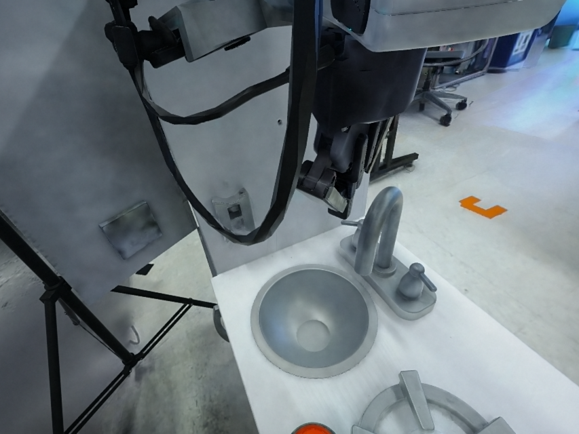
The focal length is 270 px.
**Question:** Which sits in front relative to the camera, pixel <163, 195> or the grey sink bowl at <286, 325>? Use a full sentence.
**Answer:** It looks like the grey sink bowl at <286, 325> is nearer.

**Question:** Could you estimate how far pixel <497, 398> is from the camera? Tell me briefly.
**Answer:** Maybe 264 mm.

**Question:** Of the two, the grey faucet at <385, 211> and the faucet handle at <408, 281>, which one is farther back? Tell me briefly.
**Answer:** The faucet handle sits farther back.

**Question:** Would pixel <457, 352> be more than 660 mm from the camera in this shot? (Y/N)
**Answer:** N

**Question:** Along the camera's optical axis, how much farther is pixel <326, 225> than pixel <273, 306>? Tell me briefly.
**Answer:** Just about 78 mm.

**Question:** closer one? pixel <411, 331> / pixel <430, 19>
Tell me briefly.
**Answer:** Going with pixel <430, 19>.

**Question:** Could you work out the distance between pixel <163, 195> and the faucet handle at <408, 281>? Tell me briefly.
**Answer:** About 477 mm, straight-line.

